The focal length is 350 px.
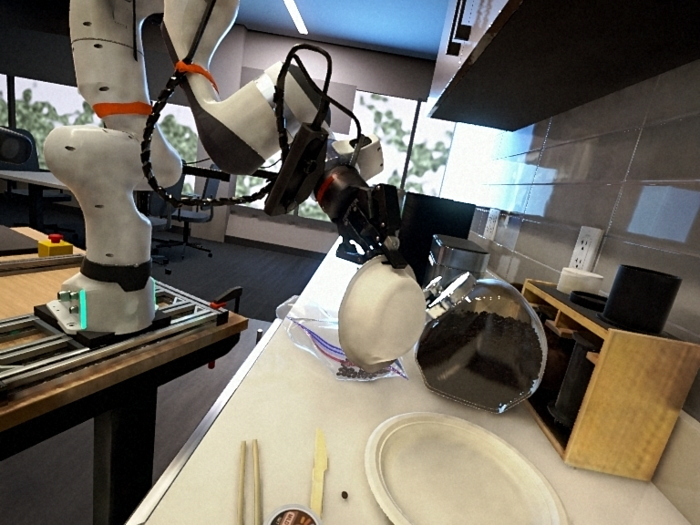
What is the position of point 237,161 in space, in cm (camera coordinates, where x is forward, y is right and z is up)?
(48.5, -15.5, 13.8)

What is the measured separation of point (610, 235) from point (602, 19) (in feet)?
1.238

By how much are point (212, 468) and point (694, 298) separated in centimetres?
66.2

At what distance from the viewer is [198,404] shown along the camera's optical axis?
5.718 feet

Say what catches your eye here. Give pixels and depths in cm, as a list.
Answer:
- black container [643,308]: 46.2 cm
- wooden organizer shelf [625,401]: 46.0 cm
- small white round container [575,275]: 62.6 cm

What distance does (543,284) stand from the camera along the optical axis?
0.685 m

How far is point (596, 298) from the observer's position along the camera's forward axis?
0.606 meters

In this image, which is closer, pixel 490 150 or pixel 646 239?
pixel 646 239

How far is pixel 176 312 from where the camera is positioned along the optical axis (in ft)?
2.920

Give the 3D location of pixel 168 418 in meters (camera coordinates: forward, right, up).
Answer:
(1.614, -0.830, -0.714)

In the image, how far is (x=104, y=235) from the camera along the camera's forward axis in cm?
66.0

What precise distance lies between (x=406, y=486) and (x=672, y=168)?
2.084 feet

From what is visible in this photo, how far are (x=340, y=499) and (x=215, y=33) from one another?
2.134 ft

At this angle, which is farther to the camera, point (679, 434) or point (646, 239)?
point (646, 239)

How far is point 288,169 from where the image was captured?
1.467 ft

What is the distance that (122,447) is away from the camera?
750 mm

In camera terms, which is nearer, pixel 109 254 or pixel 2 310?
pixel 109 254

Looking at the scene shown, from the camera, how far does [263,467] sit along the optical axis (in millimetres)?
396
